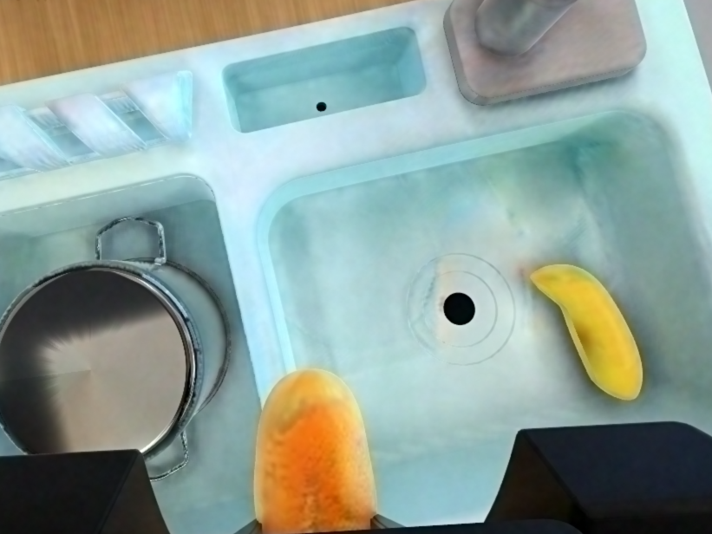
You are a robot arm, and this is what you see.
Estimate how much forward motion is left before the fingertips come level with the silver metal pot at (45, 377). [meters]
Approx. 0.061 m

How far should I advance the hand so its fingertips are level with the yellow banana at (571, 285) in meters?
Approx. 0.111 m

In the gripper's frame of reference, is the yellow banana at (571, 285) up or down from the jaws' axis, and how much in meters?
Up: 0.027 m

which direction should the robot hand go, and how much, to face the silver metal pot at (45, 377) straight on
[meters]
Left: 0.105 m / up: 0.014 m

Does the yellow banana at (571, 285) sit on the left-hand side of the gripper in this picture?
Nope

